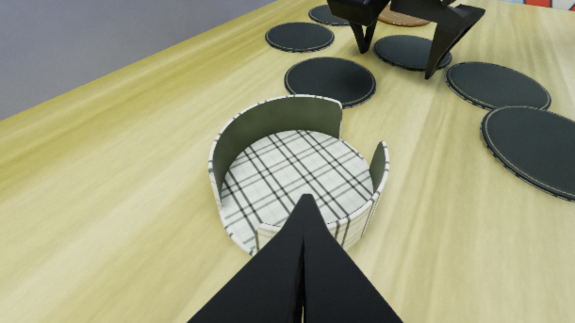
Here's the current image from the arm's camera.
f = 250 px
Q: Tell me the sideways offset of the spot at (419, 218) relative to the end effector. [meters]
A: 0.074m to the right
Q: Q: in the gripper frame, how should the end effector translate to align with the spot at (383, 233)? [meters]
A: 0.047m to the right, 0.049m down
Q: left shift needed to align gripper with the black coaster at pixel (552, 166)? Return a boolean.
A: False
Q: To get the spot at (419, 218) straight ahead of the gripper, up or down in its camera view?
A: Down
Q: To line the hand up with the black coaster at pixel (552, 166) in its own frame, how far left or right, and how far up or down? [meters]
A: 0.190m to the right, 0.032m down
